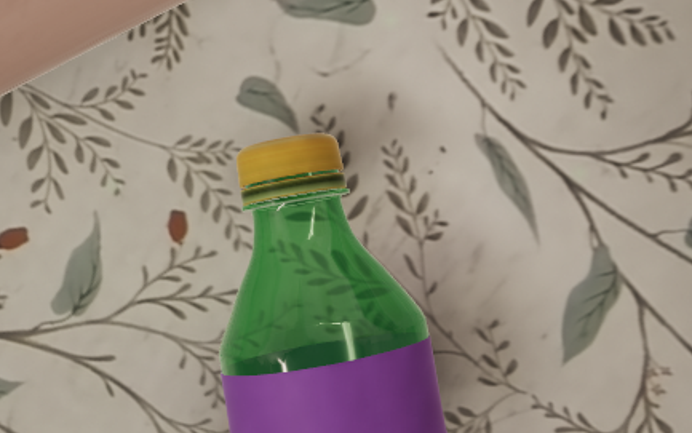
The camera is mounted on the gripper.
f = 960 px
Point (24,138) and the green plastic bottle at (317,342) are 11.9 centimetres apart.
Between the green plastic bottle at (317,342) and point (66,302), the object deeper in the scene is point (66,302).
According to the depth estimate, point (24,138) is 29.4 centimetres from the camera.
